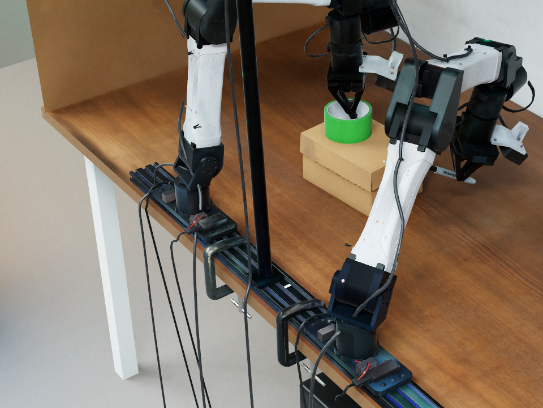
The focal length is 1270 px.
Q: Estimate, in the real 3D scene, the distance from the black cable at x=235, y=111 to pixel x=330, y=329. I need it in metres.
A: 0.37 m
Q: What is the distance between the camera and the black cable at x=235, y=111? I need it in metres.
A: 1.98 m
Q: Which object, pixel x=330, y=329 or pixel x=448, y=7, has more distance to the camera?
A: pixel x=448, y=7
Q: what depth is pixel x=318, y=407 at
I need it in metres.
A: 2.40 m
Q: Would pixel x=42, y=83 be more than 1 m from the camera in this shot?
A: yes
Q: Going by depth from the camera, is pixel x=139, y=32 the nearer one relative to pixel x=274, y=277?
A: no
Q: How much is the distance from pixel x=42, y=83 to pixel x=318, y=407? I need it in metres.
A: 0.90 m
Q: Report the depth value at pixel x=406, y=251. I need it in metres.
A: 2.23 m
